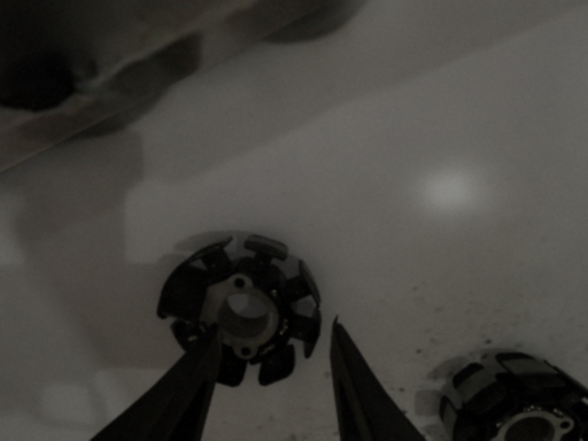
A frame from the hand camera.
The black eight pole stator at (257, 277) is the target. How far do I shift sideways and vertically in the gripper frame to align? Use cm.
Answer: Left 1.1 cm; up 1.5 cm.
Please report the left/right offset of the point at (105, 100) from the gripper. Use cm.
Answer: Left 7.7 cm.
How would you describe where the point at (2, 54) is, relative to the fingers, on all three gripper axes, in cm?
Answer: Left 11.6 cm; up 11.0 cm; forward 4.6 cm.
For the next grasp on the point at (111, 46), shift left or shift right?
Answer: Left.
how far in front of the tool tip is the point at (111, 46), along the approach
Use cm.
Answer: About 4.7 cm.
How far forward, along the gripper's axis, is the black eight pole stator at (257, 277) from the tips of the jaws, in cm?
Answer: About 1.9 cm.
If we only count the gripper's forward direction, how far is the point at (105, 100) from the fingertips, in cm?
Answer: About 4.3 cm.
